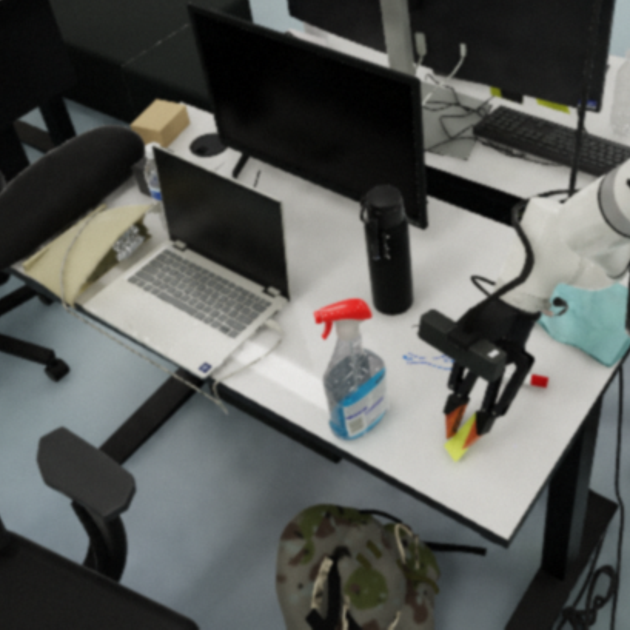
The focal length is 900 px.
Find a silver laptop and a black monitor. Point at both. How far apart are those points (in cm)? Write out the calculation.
Silver laptop: pixel (230, 228), depth ≈ 166.0 cm
Black monitor: pixel (285, 122), depth ≈ 180.0 cm
Offset in the image plane ≈ 23.4 cm
Depth offset = 180.0 - 166.0 = 14.0 cm
Distance = sqrt(offset in the image plane^2 + depth offset^2) = sqrt(23.4^2 + 14.0^2) = 27.3 cm
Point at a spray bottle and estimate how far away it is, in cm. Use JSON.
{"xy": [362, 387], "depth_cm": 136.8}
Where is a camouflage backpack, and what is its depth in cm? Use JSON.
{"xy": [313, 576], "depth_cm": 180.1}
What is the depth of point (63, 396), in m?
2.540
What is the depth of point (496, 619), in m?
2.011
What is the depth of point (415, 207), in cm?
172.0
